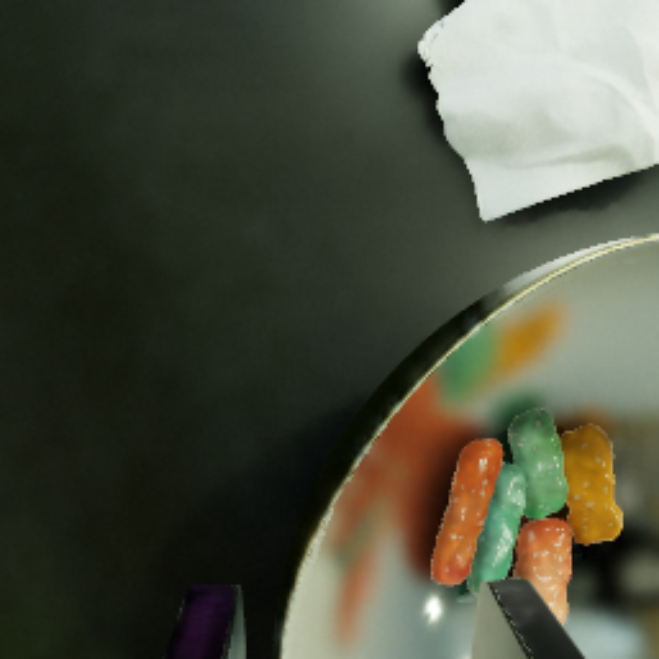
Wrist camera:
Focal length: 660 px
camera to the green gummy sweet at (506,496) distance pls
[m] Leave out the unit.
0.139
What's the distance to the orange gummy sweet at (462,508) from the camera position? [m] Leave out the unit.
0.137
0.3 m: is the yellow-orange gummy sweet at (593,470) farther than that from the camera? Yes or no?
no
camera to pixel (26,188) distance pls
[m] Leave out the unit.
0.124
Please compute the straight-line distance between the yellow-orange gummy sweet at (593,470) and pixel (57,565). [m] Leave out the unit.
0.122
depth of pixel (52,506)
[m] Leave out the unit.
0.132
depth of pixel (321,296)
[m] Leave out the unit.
0.137
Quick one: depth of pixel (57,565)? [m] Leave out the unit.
0.133
